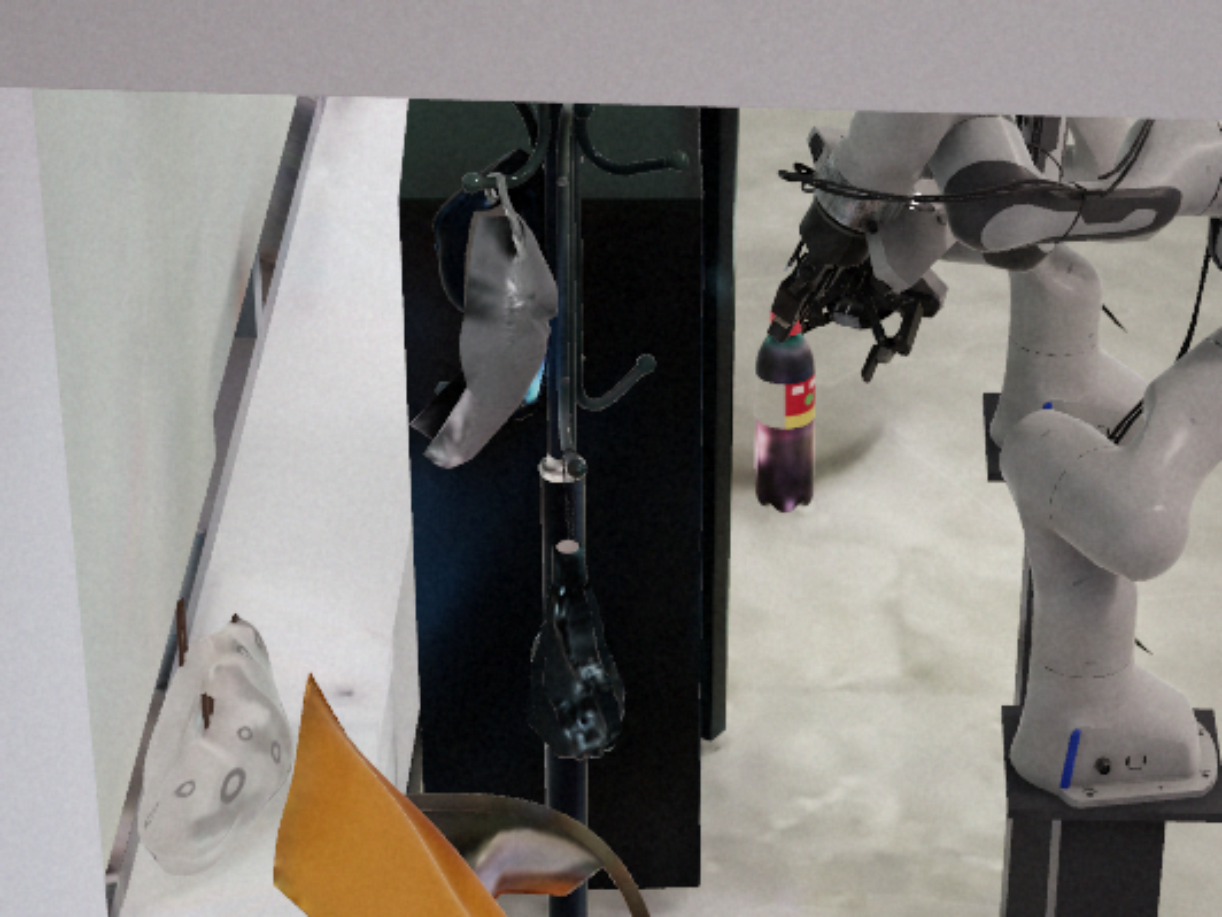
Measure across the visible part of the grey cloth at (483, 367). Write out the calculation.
Real size ~ 26.9 cm
Endpoints: (454, 466), (527, 225)
Size in the image = sqrt((527 - 454)**2 + (466 - 225)**2) = 252 px
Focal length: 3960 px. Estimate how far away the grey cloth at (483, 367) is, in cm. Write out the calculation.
Distance = focal length * real size / size in the image = 3960 * 26.9 / 252 = 422.7 cm
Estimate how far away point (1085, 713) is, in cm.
419.7
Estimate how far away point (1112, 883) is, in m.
4.324
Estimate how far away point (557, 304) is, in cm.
430.5
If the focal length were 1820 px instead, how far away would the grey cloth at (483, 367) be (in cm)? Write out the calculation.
Distance = focal length * real size / size in the image = 1820 * 26.9 / 252 = 194.3 cm
